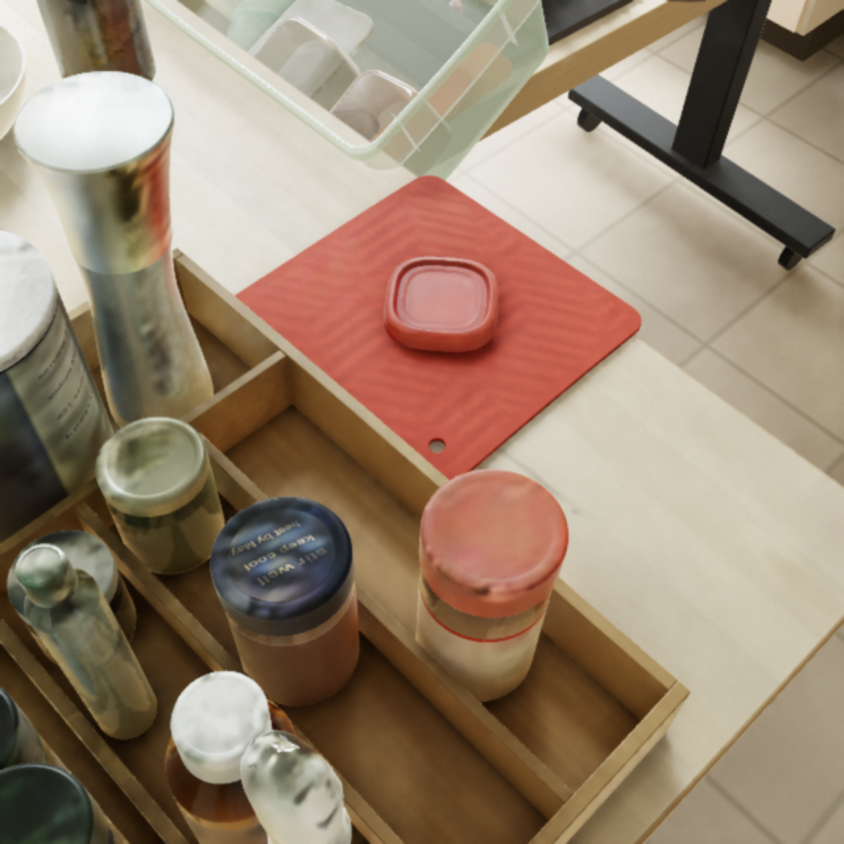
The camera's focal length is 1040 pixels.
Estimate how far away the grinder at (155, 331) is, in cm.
50.9
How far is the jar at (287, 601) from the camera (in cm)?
43.0
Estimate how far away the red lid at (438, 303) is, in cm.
62.8
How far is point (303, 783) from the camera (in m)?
0.31
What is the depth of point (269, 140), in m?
0.72
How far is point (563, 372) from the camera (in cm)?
60.4
